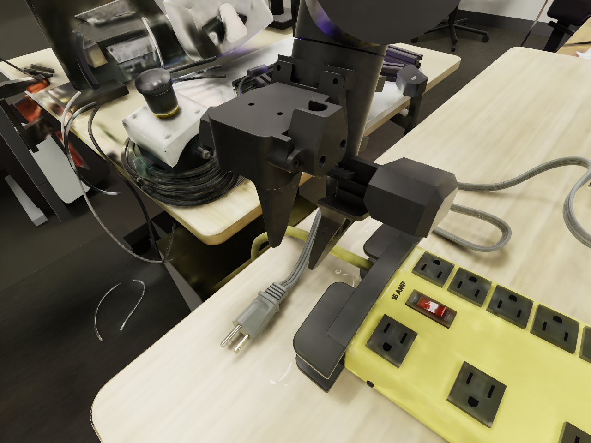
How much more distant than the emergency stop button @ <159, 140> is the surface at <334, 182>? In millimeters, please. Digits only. 108
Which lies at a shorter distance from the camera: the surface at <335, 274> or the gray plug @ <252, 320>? gray plug @ <252, 320>
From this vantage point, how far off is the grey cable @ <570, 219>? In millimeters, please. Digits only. 272
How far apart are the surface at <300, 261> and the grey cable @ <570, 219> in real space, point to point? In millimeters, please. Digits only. 229
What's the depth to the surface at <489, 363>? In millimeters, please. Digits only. 214
